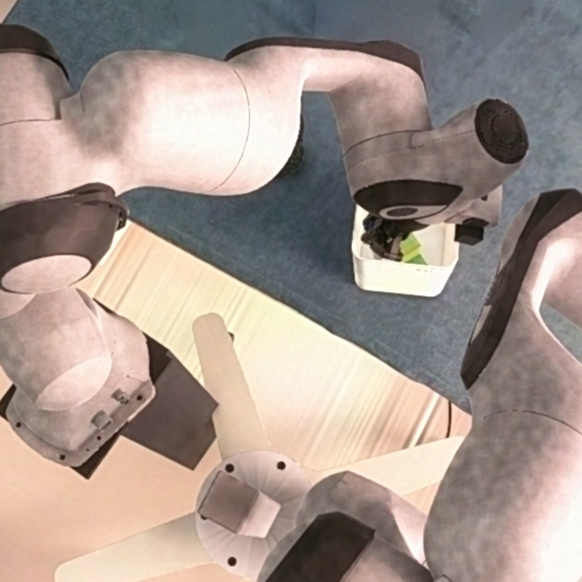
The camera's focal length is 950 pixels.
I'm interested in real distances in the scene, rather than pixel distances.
Tell me how far it is between the spot at 132,558 and the spot at 164,355. Use a full sentence. The distance separating the spot at 132,558 and the spot at 164,355 is roughly 0.64 metres.
Tell me how far it is between the spot at 254,150 and the spot at 569,326. Use a full sentence. The distance separating the spot at 254,150 and the spot at 569,326 is roughly 0.73 metres.
Tell me how far it is between the spot at 353,208 and the spot at 459,117. Use a full sentence. The distance separating the spot at 353,208 and the spot at 459,117 is roughly 0.47 metres.
Tell me the distance from the camera to the spot at 459,117. Use a full sentence. The depth of the spot at 459,117 is 0.94 metres.
